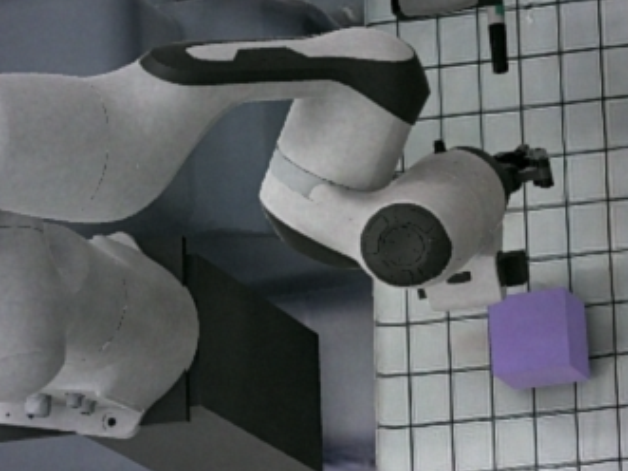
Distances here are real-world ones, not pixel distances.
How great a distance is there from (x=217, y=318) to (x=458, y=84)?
31.2 cm

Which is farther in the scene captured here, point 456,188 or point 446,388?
point 446,388

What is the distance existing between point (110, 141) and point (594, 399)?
2.186 ft

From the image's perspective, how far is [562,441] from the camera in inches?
152.25

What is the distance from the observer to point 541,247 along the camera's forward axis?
3914 mm

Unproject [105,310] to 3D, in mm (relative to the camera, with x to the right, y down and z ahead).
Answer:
(-179, 64, 3830)

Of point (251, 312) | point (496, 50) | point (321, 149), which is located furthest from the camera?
point (251, 312)

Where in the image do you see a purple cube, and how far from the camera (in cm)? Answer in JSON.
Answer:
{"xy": [518, 323], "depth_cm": 383.2}

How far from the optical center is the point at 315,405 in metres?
4.309

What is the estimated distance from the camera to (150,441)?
13.543 feet

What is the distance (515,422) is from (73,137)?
0.681m

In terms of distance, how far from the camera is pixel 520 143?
3.943 m

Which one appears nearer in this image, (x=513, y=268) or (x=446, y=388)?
(x=513, y=268)

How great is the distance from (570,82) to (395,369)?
29.6cm

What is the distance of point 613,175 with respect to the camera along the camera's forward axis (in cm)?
390.8

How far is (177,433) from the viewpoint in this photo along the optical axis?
4.099m

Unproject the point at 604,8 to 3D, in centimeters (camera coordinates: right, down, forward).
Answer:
(25.7, -20.1, 394.7)

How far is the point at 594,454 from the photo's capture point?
3855 mm
